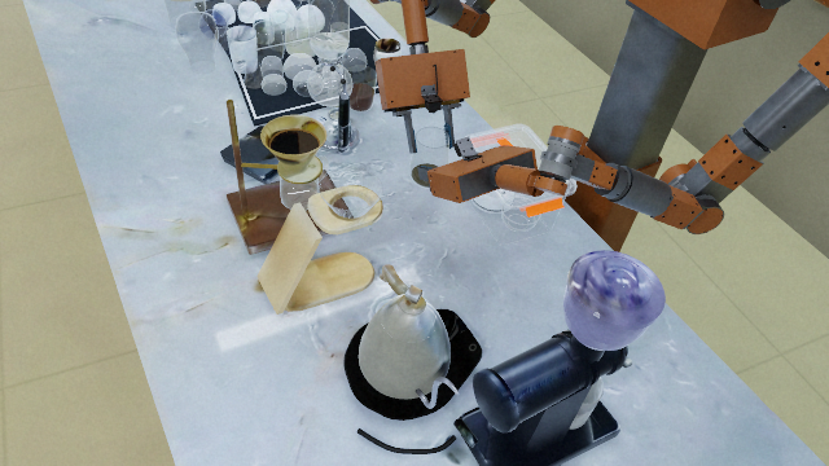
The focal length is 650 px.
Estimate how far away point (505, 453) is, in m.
0.98
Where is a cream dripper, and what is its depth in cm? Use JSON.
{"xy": [293, 170], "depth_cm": 115.8}
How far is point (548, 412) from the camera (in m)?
0.88
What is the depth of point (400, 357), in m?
0.96
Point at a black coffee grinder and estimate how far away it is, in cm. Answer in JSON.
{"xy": [499, 435], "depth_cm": 99.9}
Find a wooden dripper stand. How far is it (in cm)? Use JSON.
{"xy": [286, 285], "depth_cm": 110.9}
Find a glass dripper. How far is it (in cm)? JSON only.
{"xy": [345, 187], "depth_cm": 111.1}
